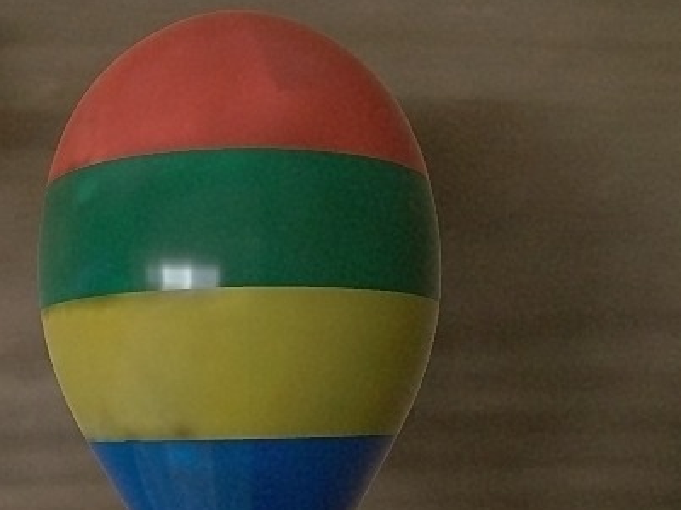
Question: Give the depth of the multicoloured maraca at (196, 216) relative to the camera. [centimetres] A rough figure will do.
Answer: 13 cm, roughly.

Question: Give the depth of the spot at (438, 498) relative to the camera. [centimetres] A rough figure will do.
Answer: 22 cm, roughly.

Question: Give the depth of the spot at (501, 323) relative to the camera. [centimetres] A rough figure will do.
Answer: 22 cm, roughly.

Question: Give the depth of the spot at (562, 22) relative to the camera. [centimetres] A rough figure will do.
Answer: 24 cm, roughly.

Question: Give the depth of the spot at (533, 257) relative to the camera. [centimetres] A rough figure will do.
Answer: 23 cm, roughly.

